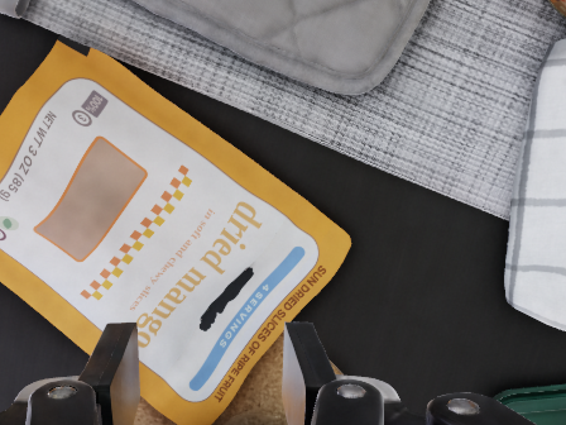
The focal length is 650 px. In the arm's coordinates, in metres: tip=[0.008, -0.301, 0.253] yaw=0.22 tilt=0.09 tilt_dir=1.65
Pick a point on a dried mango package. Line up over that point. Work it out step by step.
Dried mango package: at (76, 230)
Where the gripper would land: (211, 243)
Offset right in the image ≈ -0.067 m
Offset up in the image ≈ 0.010 m
Image right, in the arm's axes = (cos(yaw), sin(yaw)) = (cos(0.22), sin(0.22)) = (0.976, 0.218)
Image up, in the arm's axes = (-sin(yaw), cos(yaw)) = (-0.218, 0.976)
Move = offset right * image right + offset up * image up = -0.067 * (0.976, 0.218) + 0.010 * (-0.218, 0.976) = (-0.068, -0.005) m
Goal = tip + move = (0.008, -0.301) + (-0.068, -0.005) = (-0.060, -0.306) m
Length of the move = sqrt((-0.068)^2 + (-0.005)^2) = 0.068 m
Lined up already (within 0.02 m)? 0.068 >= 0.02, so no
